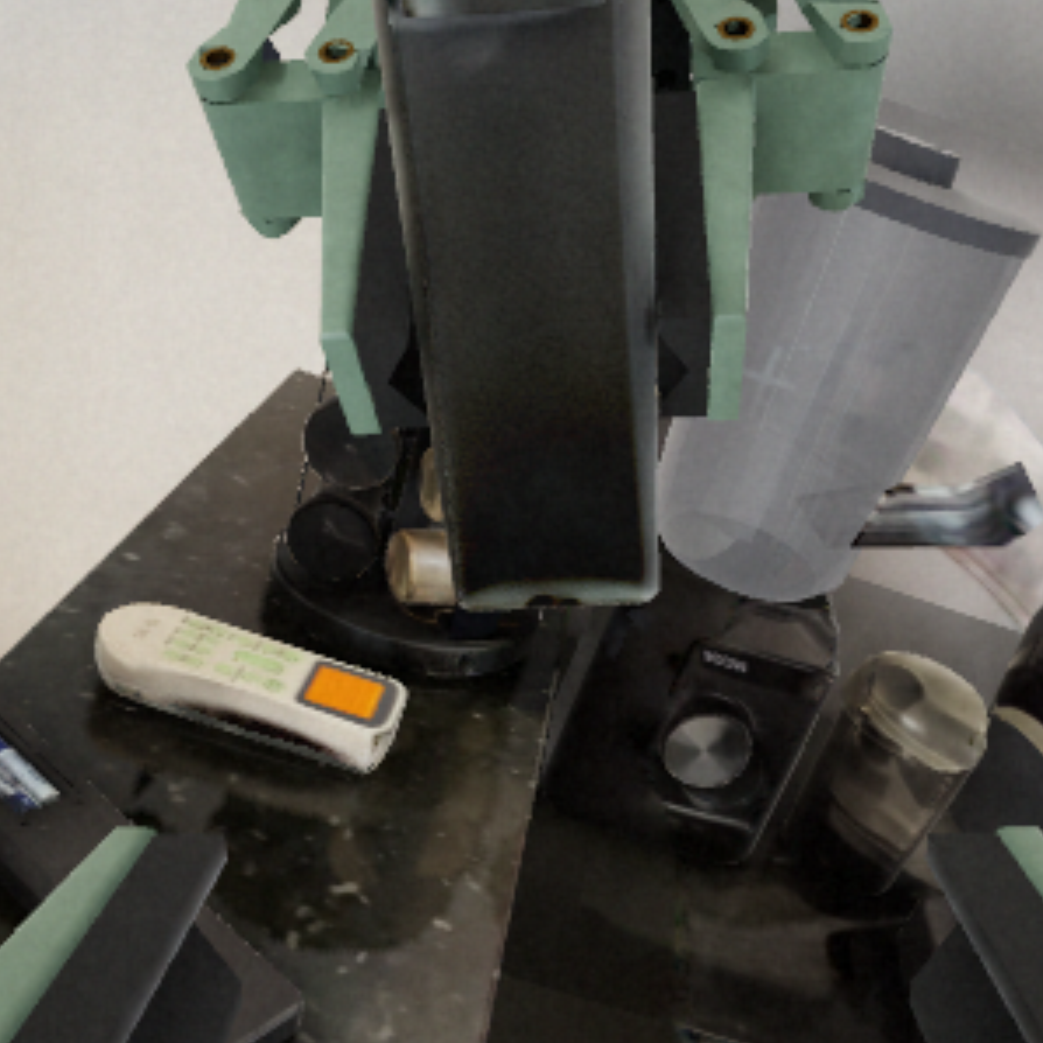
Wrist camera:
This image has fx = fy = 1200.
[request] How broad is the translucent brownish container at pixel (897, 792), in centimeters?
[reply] I'd estimate 9.7 centimeters.
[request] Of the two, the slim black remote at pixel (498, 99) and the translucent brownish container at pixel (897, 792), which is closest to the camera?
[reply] the slim black remote
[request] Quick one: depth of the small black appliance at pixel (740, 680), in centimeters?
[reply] Maybe 79.0 centimeters.
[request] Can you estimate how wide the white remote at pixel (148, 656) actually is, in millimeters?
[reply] It's about 49 millimeters across.
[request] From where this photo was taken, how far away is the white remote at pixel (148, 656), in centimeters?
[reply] Close to 54.6 centimeters.
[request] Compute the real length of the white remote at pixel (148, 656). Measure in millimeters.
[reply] Approximately 142 millimeters.
